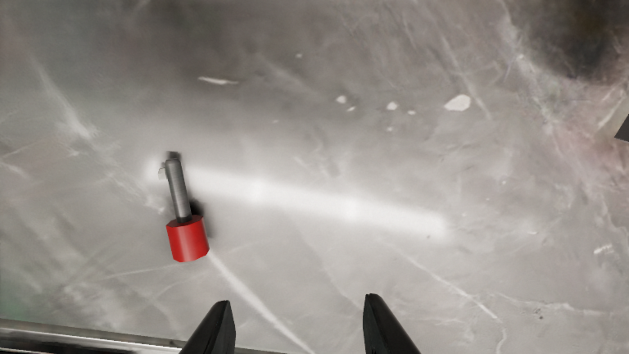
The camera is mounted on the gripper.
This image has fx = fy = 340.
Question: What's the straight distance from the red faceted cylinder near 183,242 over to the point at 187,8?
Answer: 114 millimetres.

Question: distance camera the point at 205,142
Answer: 180 millimetres.

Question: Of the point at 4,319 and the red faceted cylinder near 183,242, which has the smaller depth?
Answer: The red faceted cylinder near 183,242.

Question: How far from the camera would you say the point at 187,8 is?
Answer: 157 millimetres.

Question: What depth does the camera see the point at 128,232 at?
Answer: 194 millimetres.

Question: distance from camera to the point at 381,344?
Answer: 79 millimetres.

